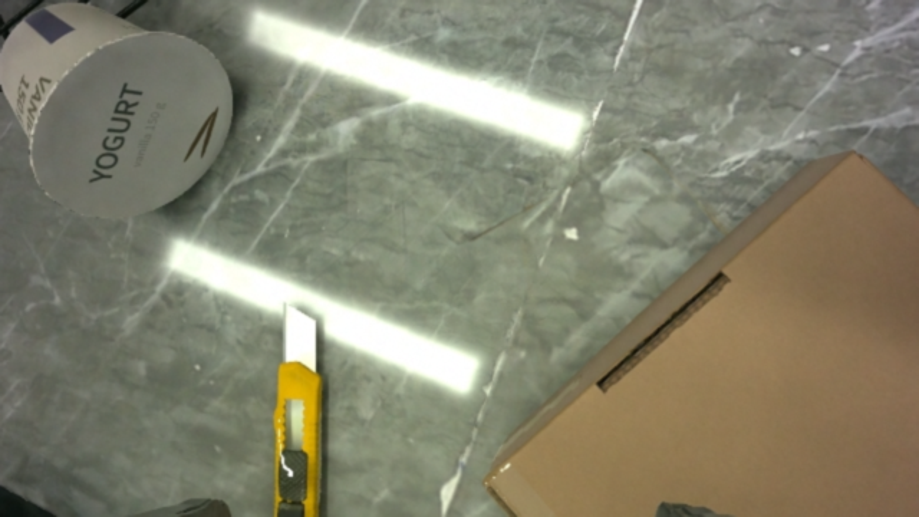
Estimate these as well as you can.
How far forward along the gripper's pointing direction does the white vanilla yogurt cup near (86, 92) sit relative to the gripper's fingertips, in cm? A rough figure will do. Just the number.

21

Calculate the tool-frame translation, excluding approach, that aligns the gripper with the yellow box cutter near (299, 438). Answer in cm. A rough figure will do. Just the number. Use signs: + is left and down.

[8, 17]

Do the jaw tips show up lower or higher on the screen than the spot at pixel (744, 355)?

lower

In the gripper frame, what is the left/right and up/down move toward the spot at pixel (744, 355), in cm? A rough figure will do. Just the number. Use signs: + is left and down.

[-10, 8]

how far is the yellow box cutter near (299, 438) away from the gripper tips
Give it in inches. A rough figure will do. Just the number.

11

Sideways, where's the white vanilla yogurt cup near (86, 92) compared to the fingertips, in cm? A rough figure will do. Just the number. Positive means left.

15

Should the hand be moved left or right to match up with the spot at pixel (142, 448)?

left

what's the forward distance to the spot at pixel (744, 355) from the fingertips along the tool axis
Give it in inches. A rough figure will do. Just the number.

5

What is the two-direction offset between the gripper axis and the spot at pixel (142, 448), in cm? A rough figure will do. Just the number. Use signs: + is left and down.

[17, 20]

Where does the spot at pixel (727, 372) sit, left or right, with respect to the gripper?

right

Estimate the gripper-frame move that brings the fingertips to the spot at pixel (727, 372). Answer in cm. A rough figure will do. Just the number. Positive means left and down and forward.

[-10, 8, 13]

